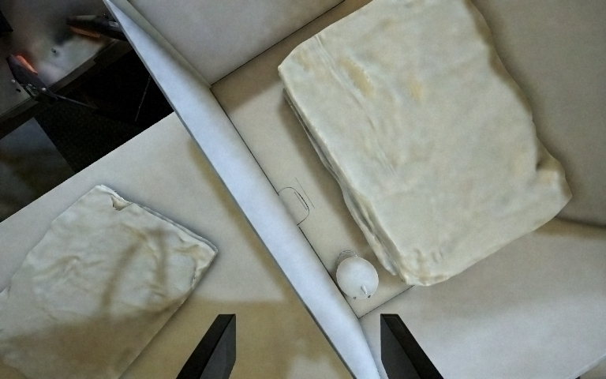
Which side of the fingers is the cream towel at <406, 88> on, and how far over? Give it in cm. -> Estimate: 10.4 cm right.
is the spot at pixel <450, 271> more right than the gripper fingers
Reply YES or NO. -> YES
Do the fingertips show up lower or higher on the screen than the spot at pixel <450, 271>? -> In the camera image, the fingertips appear lower than the spot at pixel <450, 271>.
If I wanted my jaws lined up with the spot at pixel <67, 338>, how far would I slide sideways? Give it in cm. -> About 31.9 cm left.
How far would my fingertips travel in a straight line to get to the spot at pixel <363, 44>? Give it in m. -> I'd put it at 0.242 m.
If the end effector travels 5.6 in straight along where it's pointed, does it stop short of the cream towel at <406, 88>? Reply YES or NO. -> NO
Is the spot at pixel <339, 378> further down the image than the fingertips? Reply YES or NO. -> YES.
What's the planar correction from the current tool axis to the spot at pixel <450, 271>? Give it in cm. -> It's 15.9 cm right and 2.7 cm down in the gripper's frame.
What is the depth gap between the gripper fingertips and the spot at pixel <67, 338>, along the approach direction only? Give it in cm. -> That'd be 16.9 cm.
